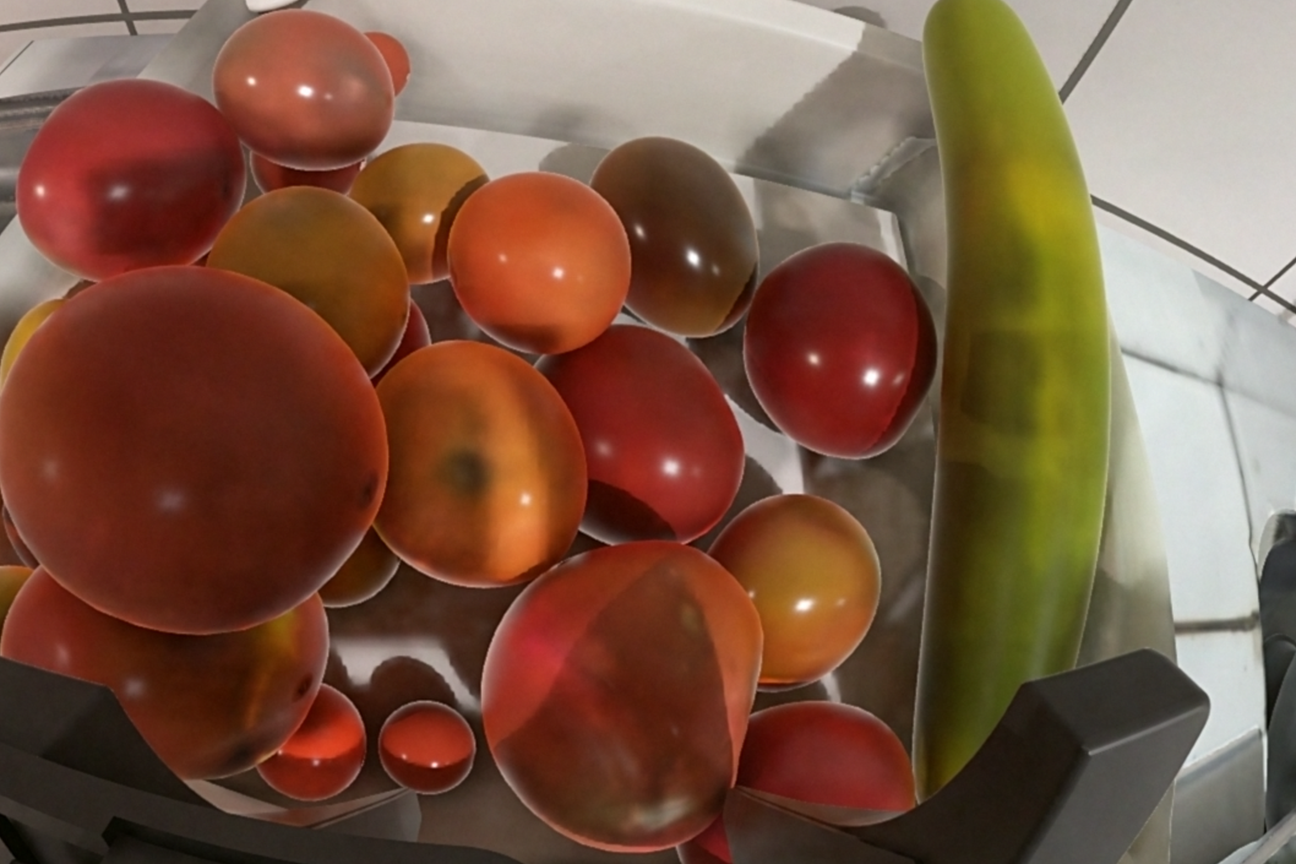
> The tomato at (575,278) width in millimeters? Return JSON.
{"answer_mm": 53}
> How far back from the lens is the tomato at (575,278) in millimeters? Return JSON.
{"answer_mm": 180}
